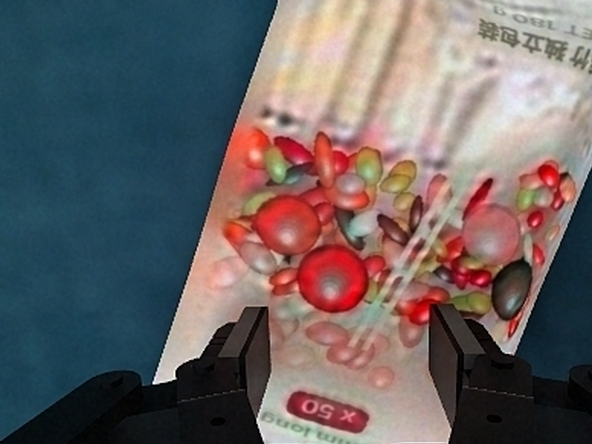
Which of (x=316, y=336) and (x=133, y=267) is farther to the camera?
(x=133, y=267)

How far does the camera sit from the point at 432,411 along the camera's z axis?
0.511 feet

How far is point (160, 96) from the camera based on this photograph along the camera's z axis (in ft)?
0.552

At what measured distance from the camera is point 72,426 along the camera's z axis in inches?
3.68

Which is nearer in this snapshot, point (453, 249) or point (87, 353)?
point (453, 249)

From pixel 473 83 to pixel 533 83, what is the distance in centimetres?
1.6

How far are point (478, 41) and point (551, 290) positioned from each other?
8.8cm

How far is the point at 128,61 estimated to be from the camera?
0.167 metres

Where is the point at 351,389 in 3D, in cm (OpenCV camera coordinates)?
(1.8, 5.3, 15.7)

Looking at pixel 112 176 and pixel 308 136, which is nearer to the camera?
pixel 308 136

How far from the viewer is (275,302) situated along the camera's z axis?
154 millimetres

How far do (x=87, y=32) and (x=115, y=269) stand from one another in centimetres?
7.8

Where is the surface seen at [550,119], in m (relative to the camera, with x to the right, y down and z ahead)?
(0.071, -0.029, 0.138)

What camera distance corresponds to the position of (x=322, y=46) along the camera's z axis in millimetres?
142

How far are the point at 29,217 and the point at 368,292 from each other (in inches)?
4.64

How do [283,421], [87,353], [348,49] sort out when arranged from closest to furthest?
[348,49]
[283,421]
[87,353]

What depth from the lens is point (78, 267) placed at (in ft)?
0.593

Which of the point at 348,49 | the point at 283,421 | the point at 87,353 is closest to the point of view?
the point at 348,49

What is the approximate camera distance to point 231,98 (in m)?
0.167

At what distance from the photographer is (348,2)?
0.454 feet

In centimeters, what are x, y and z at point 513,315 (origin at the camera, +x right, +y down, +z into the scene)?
(7.0, 3.0, 15.7)

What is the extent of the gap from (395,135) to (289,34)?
1.75 inches

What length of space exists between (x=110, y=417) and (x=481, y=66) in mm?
124
